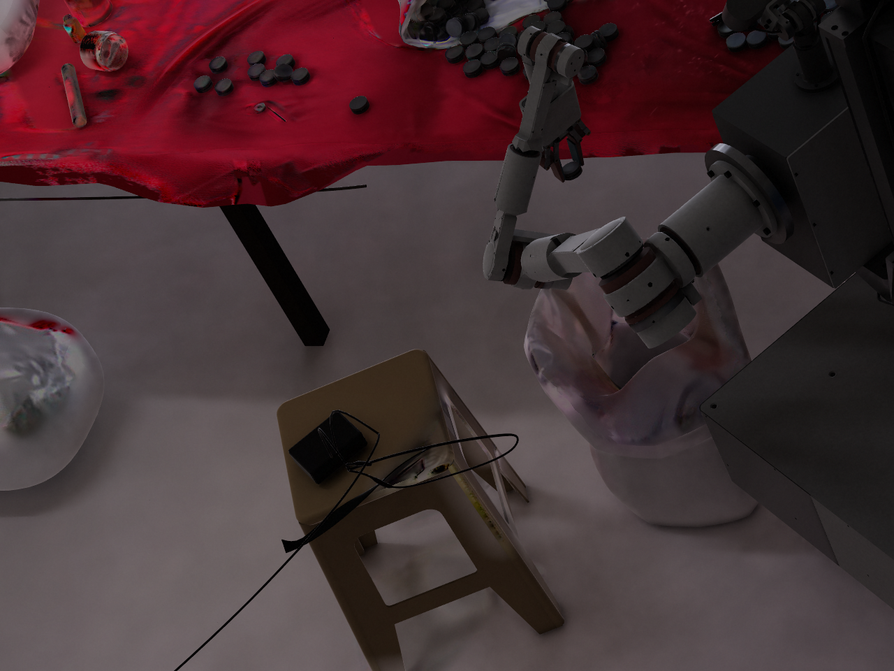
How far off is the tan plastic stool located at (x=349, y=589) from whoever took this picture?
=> 13.2 ft
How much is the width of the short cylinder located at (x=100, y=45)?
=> 0.3 ft
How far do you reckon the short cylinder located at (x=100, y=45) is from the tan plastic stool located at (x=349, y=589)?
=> 3.7 ft
